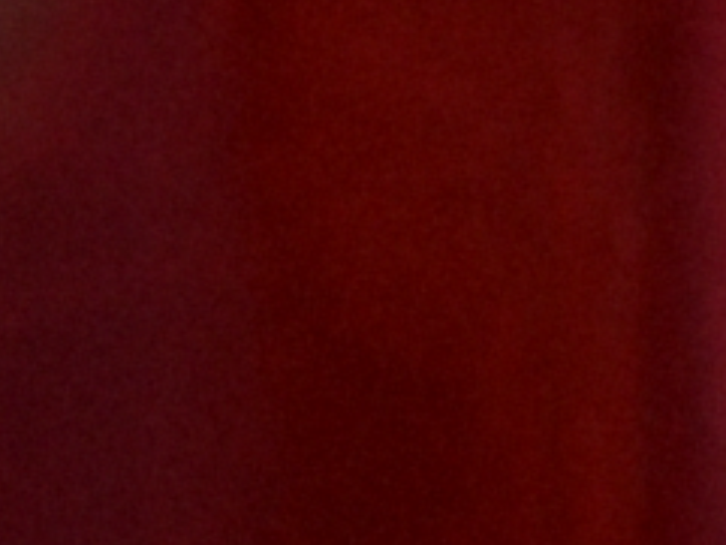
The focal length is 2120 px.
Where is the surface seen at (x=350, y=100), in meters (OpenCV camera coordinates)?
(0.000, -0.005, 0.058)

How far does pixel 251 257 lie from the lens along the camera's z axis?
58 millimetres

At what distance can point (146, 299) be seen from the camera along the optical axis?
60 millimetres

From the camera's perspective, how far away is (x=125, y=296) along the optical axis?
0.060m

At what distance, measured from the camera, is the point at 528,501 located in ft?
0.173

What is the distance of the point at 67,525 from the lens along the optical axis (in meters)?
0.059

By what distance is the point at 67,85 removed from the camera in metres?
0.063

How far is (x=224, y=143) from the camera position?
0.194 feet

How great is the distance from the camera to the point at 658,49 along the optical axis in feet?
0.179

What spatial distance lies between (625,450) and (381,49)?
0.043 ft

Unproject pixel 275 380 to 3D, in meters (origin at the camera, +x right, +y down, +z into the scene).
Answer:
(-0.002, 0.003, 0.057)

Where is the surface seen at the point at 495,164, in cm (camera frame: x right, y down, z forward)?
(0.3, -0.3, 5.5)

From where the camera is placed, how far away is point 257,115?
0.059 m
